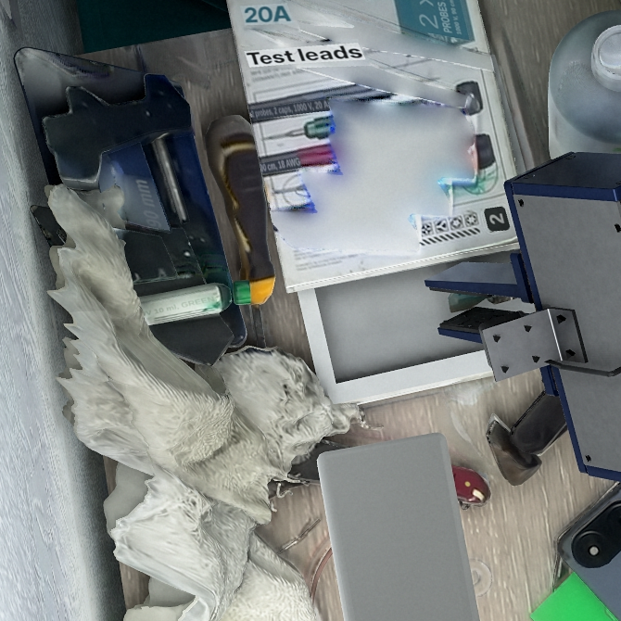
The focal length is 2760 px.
| farther from lens, the point at (437, 616) or the point at (562, 233) | point at (562, 233) |
| the white cloth at (142, 411) depth (m) | 1.39 |
| the black orange screwdriver at (241, 197) depth from viewpoint (m) | 1.48 |
| lens-to-point at (276, 41) distance (m) | 1.50 |
| Euclidean distance the black orange screwdriver at (241, 197) to the white cloth at (142, 411) (m) | 0.15 |
| the point at (86, 172) z-depth (m) | 1.47 |
| the point at (402, 333) z distance from camera (m) | 1.48 |
| measured depth of the point at (12, 14) (m) | 1.53 |
